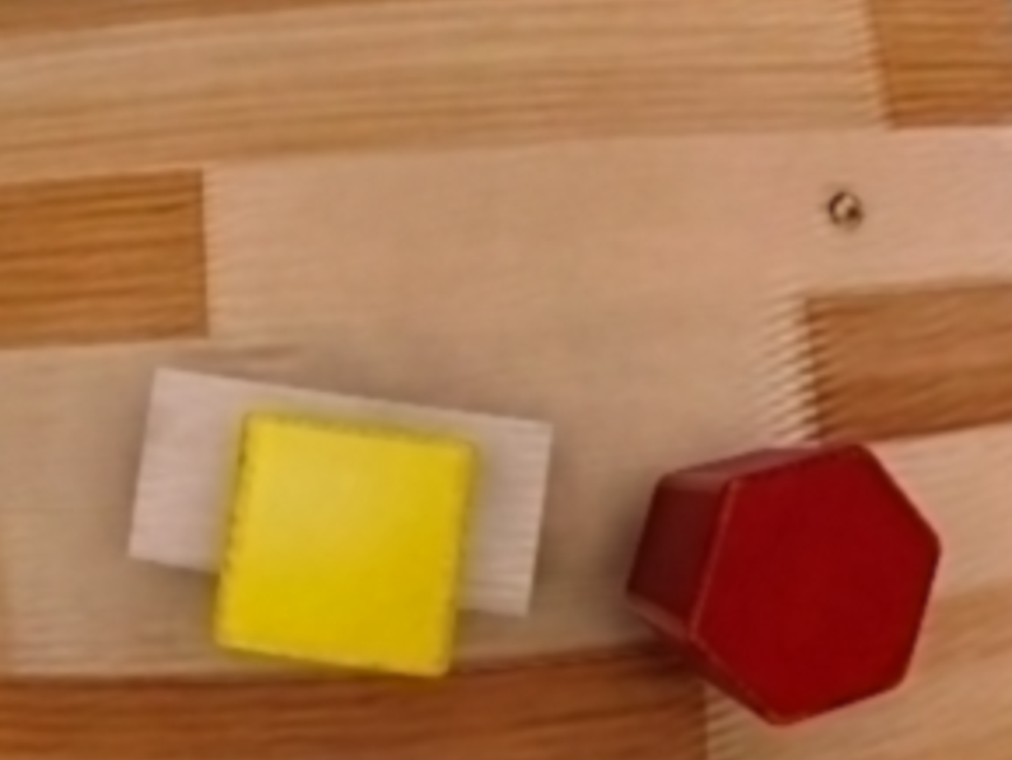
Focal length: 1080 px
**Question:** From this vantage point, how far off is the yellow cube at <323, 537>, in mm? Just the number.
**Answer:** 126

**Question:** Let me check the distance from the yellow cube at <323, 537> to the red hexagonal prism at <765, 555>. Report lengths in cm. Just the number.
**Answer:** 6.4

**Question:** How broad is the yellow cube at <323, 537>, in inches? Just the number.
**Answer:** 1.1

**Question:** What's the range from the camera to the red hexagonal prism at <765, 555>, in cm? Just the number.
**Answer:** 14.2

